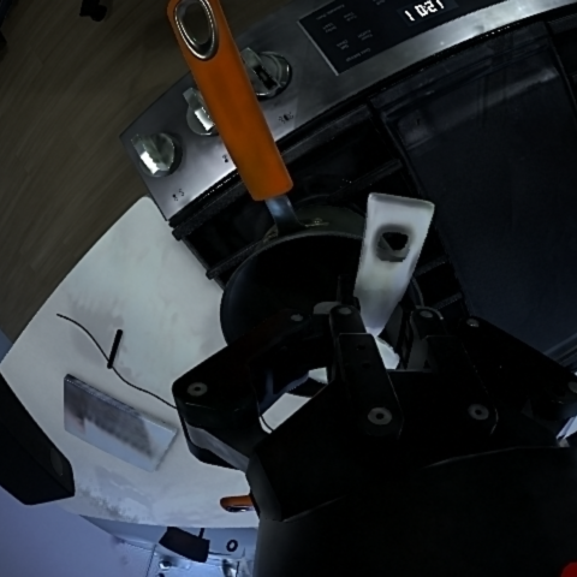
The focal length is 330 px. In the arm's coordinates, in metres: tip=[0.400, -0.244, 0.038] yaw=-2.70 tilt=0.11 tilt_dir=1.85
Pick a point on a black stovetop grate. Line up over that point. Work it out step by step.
Black stovetop grate: at (551, 27)
Spot straight below the gripper: (353, 237)
Gap right in the picture ≈ 0.217 m
Gap up in the picture ≈ 0.229 m
Picture right, in the arm's axes = (cos(yaw), sin(yaw)) = (cos(-2.70), sin(-2.70)) = (-0.904, -0.427)
Picture up, in the arm's axes = (-sin(yaw), cos(yaw)) = (0.427, -0.904)
Move = gap right × picture right + gap up × picture up = 0.217 × (-0.904, -0.427) + 0.229 × (0.427, -0.904) = (-0.098, -0.300) m
New position = tip + move = (0.400, -0.244) + (-0.098, -0.300) = (0.302, -0.544) m
Distance to move = √((-0.098)² + (-0.300)²) = 0.316 m
Lined up before moving (within 0.02 m)? 0.316 ≥ 0.02, so no
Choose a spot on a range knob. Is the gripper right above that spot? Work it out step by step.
Range knob: at (162, 148)
Spot straight below the gripper: (353, 237)
Gap right in the picture ≈ -0.199 m
Gap up in the picture ≈ 0.052 m
Picture right, in the arm's axes = (cos(yaw), sin(yaw)) = (cos(-2.70), sin(-2.70)) = (-0.904, -0.427)
Picture up, in the arm's axes = (-sin(yaw), cos(yaw)) = (0.427, -0.904)
Move = gap right × picture right + gap up × picture up = -0.199 × (-0.904, -0.427) + 0.052 × (0.427, -0.904) = (0.202, 0.038) m
New position = tip + move = (0.400, -0.244) + (0.202, 0.038) = (0.602, -0.206) m
Distance to move = √(0.202² + 0.038²) = 0.206 m
Lined up (within 0.02 m)? 0.206 ≥ 0.02, so no
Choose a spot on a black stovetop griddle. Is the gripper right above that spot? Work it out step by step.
Black stovetop griddle: at (537, 201)
Spot straight below the gripper: (353, 237)
Gap right in the picture ≈ 0.233 m
Gap up in the picture ≈ 0.024 m
Picture right, in the arm's axes = (cos(yaw), sin(yaw)) = (cos(-2.70), sin(-2.70)) = (-0.904, -0.427)
Picture up, in the arm's axes = (-sin(yaw), cos(yaw)) = (0.427, -0.904)
Move = gap right × picture right + gap up × picture up = 0.233 × (-0.904, -0.427) + 0.024 × (0.427, -0.904) = (-0.200, -0.121) m
New position = tip + move = (0.400, -0.244) + (-0.200, -0.121) = (0.200, -0.365) m
Distance to move = √((-0.200)² + (-0.121)²) = 0.234 m
Lined up (within 0.02 m)? 0.234 ≥ 0.02, so no
